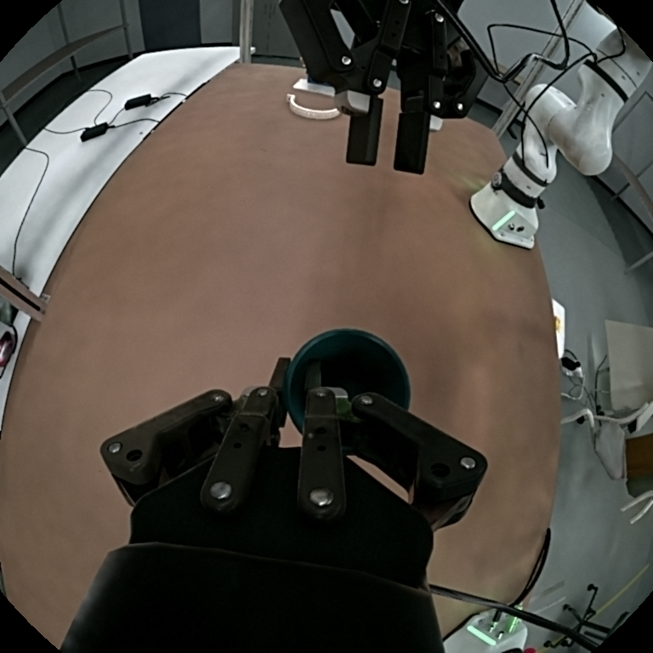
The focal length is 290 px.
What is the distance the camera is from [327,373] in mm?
183

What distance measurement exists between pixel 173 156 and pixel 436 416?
823 millimetres

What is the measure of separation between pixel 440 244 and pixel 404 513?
617 mm

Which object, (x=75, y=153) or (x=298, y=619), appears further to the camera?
(x=75, y=153)

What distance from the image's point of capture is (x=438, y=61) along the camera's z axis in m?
0.099

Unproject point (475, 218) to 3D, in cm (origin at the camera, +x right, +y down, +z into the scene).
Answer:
(38.6, -28.0, 64.4)

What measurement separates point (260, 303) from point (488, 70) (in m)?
0.439

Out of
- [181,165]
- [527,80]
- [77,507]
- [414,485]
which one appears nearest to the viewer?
[414,485]

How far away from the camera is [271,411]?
4.17 inches

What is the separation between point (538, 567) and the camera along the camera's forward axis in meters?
0.354

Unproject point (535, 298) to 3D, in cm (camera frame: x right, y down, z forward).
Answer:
(52.2, -7.1, 59.1)

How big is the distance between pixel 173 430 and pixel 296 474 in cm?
4.9

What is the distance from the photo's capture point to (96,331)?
1.319ft

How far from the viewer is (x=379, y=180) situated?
0.629m

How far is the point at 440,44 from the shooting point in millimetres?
94

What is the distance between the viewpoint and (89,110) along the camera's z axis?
0.638 m

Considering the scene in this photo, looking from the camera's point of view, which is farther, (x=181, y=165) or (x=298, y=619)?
(x=181, y=165)
